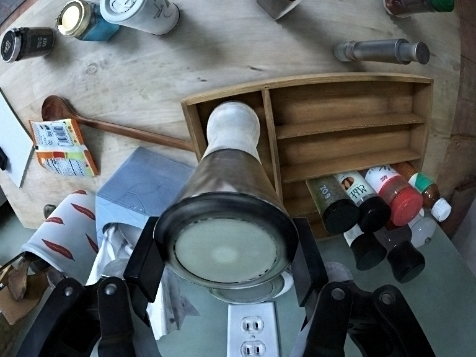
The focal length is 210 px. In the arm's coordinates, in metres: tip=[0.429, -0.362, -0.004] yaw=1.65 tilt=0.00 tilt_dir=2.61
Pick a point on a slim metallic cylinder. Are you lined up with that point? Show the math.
Slim metallic cylinder: at (400, 56)
Spot straight below the gripper: (229, 186)
Error right in the picture ≈ 0.146 m
Error up in the picture ≈ 0.104 m
Picture right, in the arm's axes = (cos(yaw), sin(yaw)) = (cos(1.65), sin(1.65)) = (-0.079, 0.997)
Picture up, in the arm's axes = (-sin(yaw), cos(yaw)) = (-0.997, -0.079)
Move = error right · picture right + error up · picture up = 0.146 · (-0.079, 0.997) + 0.104 · (-0.997, -0.079) = (-0.115, 0.137) m
Target = tip + move = (0.429, -0.362) + (-0.115, 0.137) = (0.314, -0.225) m
Distance to move = √((-0.115)² + 0.137²) = 0.179 m
Lined up (within 0.02 m)? 0.179 ≥ 0.02, so no
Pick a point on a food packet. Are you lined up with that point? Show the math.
Food packet: at (64, 136)
Spot straight below the gripper: (229, 186)
Error right in the picture ≈ -0.263 m
Error up in the picture ≈ 0.006 m
Picture right, in the arm's axes = (cos(yaw), sin(yaw)) = (cos(1.65), sin(1.65)) = (-0.079, 0.997)
Picture up, in the arm's axes = (-sin(yaw), cos(yaw)) = (-0.997, -0.079)
Move = error right · picture right + error up · picture up = -0.263 · (-0.079, 0.997) + 0.006 · (-0.997, -0.079) = (0.015, -0.263) m
Target = tip + move = (0.429, -0.362) + (0.015, -0.263) = (0.444, -0.625) m
Distance to move = √(0.015² + (-0.263)²) = 0.263 m
Lined up (within 0.02 m)? 0.263 ≥ 0.02, so no
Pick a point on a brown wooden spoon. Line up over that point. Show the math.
Brown wooden spoon: at (59, 110)
Spot straight below the gripper: (229, 186)
Error right in the picture ≈ -0.301 m
Error up in the picture ≈ 0.044 m
Picture right, in the arm's axes = (cos(yaw), sin(yaw)) = (cos(1.65), sin(1.65)) = (-0.079, 0.997)
Picture up, in the arm's axes = (-sin(yaw), cos(yaw)) = (-0.997, -0.079)
Move = error right · picture right + error up · picture up = -0.301 · (-0.079, 0.997) + 0.044 · (-0.997, -0.079) = (-0.020, -0.304) m
Target = tip + move = (0.429, -0.362) + (-0.020, -0.304) = (0.409, -0.666) m
Distance to move = √((-0.020)² + (-0.304)²) = 0.305 m
Lined up before the move (within 0.02 m)? 0.305 ≥ 0.02, so no
